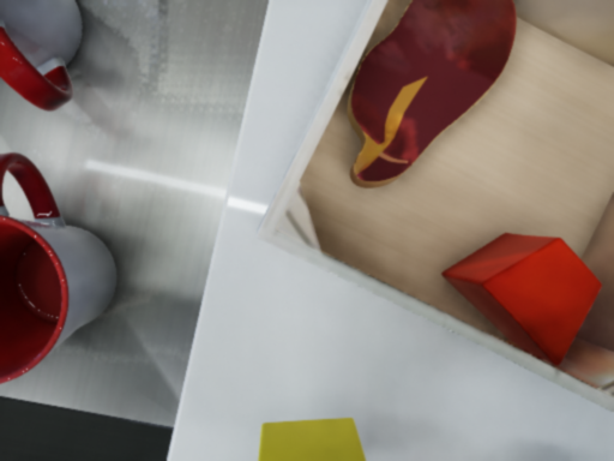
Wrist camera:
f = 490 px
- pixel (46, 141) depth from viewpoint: 358mm
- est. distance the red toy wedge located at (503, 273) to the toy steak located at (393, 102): 76mm
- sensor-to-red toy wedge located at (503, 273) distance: 166mm
